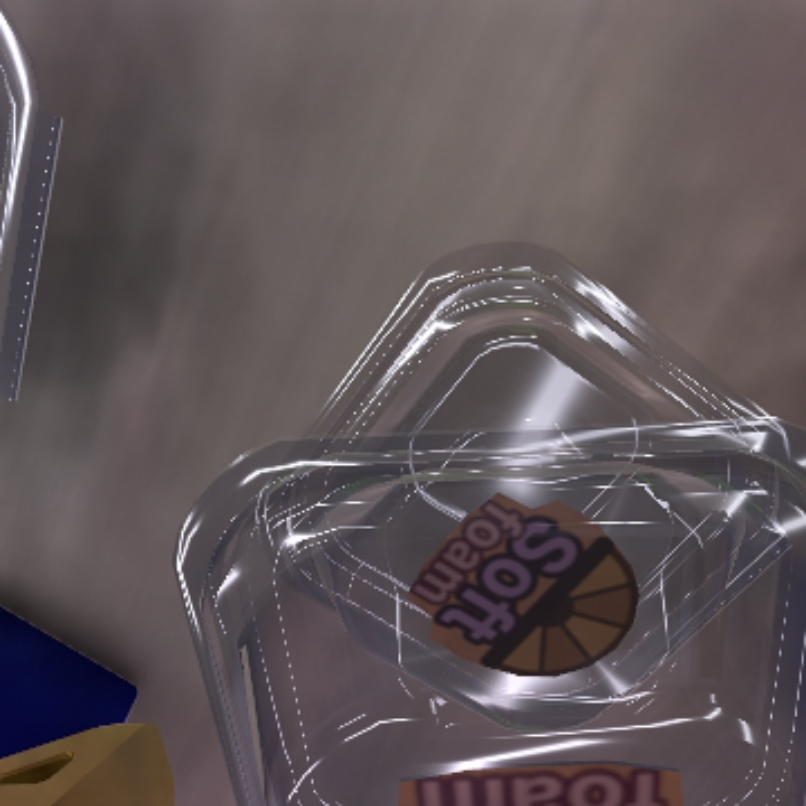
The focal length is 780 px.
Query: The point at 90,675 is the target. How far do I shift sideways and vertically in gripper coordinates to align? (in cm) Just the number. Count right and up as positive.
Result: (-9.6, -5.5)
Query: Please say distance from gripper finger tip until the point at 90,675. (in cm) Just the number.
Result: 13.1
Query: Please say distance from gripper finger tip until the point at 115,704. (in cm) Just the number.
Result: 12.8
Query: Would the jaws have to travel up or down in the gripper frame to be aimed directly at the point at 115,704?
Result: down
